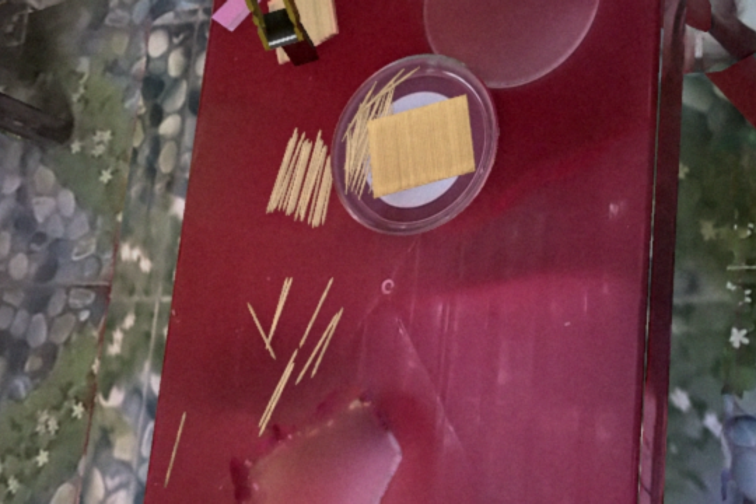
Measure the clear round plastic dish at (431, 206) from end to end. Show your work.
Real size ≈ 14.8 cm
Opposite edges: (372, 229), (457, 60)
Size in the image = √((457 - 372)² + (229 - 60)²) = 189 px
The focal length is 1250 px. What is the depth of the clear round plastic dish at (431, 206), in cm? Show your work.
Distance from the camera = focal length · real size / size in the image = 1250 · 14.8 / 189 = 97.9 cm
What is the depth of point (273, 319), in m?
1.008
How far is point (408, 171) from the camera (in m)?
0.977
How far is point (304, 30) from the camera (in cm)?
102.5
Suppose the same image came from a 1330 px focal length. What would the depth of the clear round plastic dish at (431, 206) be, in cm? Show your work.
Distance from the camera = focal length · real size / size in the image = 1330 · 14.8 / 189 = 104.1 cm
